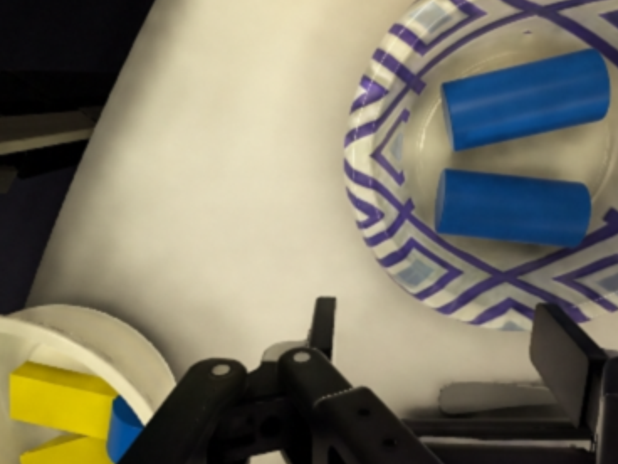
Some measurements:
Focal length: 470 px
viewer distance to the yellow block @ (46, 387) (m): 0.272
the blue block @ (566, 103) camera range (m): 0.173
the blue cylinder @ (499, 217) / the silver spoon @ (499, 395) distance (m): 0.113
camera-to-point (10, 131) distance (m): 0.213
the silver spoon @ (499, 395) depth estimate (m): 0.248
point (491, 283) depth from viewpoint (m): 0.209
depth to point (168, 162) (m): 0.241
